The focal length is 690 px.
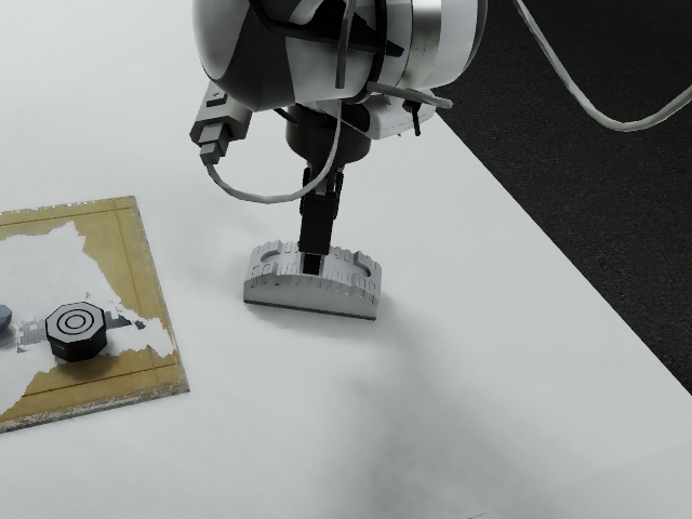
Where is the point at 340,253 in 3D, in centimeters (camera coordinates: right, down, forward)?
(-0.6, -0.6, 71.3)

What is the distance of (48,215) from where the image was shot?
2.532 feet

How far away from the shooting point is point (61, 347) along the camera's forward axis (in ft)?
2.01

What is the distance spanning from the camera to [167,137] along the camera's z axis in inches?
36.36

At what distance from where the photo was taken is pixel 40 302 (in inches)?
26.59

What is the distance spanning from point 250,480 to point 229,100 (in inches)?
11.95

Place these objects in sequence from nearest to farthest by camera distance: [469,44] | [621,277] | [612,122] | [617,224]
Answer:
[612,122]
[469,44]
[621,277]
[617,224]

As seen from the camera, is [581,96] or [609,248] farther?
[609,248]

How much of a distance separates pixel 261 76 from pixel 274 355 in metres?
0.35

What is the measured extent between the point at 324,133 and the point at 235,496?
0.30 meters

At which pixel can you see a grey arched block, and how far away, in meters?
(342, 276), 0.691 meters

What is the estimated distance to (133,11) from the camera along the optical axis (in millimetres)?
1205

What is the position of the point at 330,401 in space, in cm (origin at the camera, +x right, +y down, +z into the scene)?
(-1.4, 13.0, 63.3)

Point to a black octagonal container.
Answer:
(84, 336)

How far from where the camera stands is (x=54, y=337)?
2.003ft

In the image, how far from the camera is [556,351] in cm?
71.5

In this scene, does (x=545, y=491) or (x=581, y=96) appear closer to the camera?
(x=581, y=96)

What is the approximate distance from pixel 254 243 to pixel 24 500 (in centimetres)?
35.5

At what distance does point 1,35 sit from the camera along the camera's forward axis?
3.549 feet
